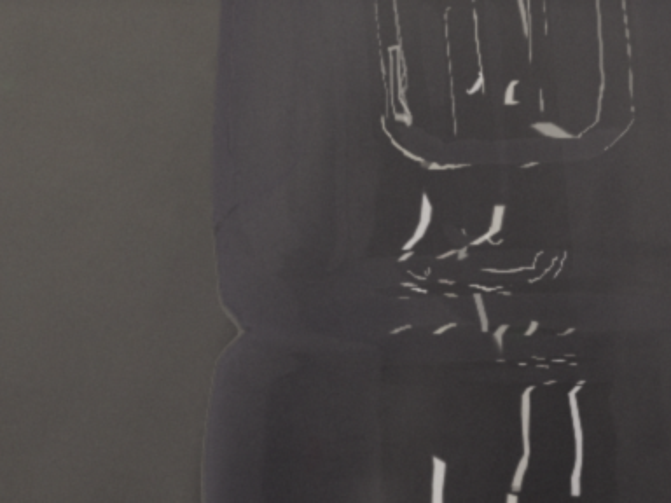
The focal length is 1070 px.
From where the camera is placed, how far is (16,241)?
0.20 meters

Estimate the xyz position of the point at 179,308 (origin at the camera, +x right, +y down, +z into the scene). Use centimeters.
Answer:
(-2.7, 1.0, 18.6)

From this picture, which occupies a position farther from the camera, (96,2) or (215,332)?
(96,2)

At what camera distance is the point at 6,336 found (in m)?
0.20

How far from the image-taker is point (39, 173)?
20.4cm

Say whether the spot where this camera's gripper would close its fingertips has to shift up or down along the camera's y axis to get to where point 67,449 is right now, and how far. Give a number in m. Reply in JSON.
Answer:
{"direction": "down", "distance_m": 0.021}

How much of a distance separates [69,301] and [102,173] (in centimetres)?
2.4

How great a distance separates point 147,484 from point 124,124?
6.6 centimetres

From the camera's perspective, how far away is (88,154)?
0.20 metres

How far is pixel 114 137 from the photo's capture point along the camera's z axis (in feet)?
0.65

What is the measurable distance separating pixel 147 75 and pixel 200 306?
4.7cm

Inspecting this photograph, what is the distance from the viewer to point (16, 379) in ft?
0.64

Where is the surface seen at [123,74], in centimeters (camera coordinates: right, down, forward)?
(-4.0, -3.3, 20.2)

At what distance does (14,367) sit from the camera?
0.642 feet

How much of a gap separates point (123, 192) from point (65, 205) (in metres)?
0.01

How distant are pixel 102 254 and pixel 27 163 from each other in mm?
27

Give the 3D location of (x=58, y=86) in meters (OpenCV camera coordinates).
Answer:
(-0.053, -0.032, 0.207)

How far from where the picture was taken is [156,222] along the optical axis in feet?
0.63

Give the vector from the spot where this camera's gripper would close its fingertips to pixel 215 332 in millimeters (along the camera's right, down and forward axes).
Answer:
(-27, 0, 71)

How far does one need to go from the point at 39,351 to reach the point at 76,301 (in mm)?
11

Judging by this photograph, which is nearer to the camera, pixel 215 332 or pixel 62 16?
pixel 215 332

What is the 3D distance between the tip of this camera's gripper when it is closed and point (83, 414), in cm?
9.3

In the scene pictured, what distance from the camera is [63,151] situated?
203 millimetres
